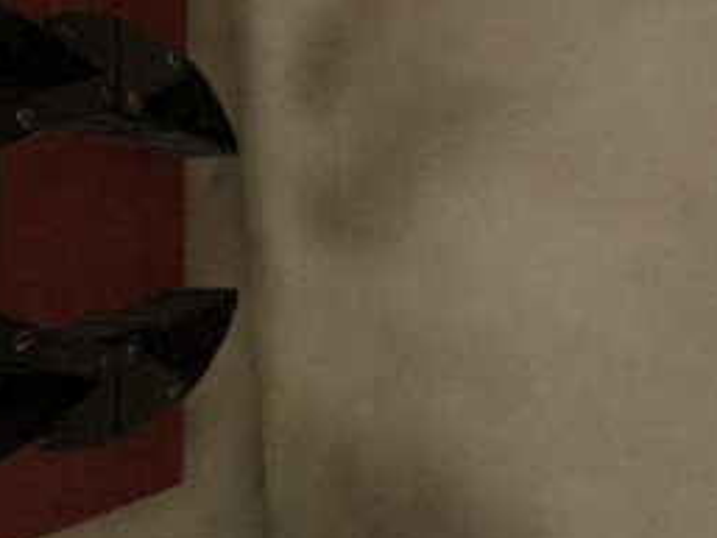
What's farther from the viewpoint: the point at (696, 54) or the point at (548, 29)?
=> The point at (548, 29).
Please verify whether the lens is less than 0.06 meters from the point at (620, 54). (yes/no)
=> No.
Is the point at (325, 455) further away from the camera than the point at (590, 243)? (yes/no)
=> Yes.
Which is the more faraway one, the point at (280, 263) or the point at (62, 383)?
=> The point at (280, 263).
